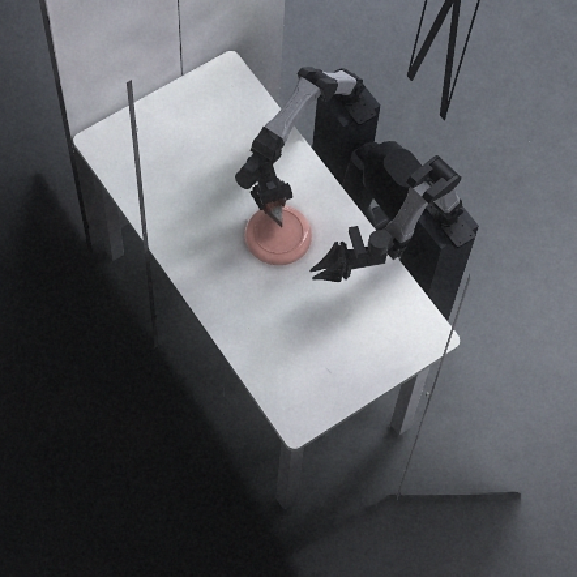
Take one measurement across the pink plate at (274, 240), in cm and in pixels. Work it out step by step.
True size ≈ 19.6 cm
Edge pixels: (246, 242), (311, 229)
Size in pixels = √((311 − 246)² + (242 − 229)²) = 66 px
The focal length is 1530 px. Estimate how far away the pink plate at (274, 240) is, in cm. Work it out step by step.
Depth = focal length × true size / size in pixels = 1530 × 19.6 / 66 = 454.4 cm
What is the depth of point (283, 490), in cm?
477.2
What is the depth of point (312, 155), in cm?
465.3
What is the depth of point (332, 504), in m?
4.942
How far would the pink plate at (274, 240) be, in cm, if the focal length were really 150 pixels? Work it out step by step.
Depth = focal length × true size / size in pixels = 150 × 19.6 / 66 = 44.5 cm
